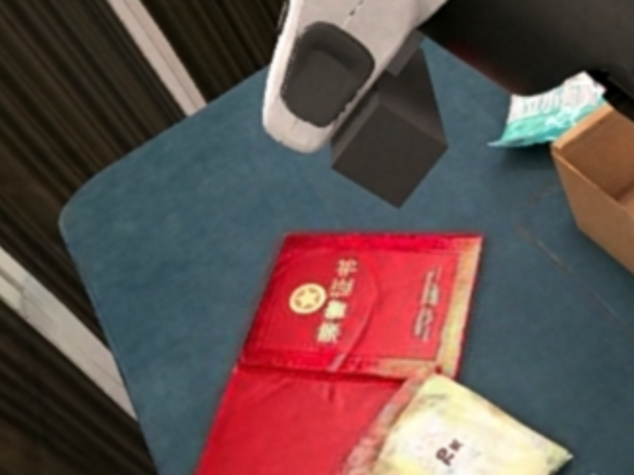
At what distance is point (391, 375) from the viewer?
0.792m

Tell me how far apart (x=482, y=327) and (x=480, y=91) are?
297 millimetres

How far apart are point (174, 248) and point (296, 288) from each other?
6.98 inches

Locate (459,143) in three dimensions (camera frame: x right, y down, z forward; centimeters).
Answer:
(15.3, -10.1, 92.8)

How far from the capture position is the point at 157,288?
3.175 feet

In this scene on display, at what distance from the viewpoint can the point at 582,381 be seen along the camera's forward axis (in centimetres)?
72.8

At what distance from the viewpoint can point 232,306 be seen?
3.001 ft

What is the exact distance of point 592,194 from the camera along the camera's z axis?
713 millimetres

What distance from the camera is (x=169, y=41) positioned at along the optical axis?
171.9 cm

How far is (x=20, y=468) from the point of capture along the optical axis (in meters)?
1.225

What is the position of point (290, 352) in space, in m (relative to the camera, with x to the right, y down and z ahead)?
(-0.023, 0.107, 0.847)

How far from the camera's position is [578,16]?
0.241m

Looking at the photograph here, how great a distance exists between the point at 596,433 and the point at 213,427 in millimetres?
341
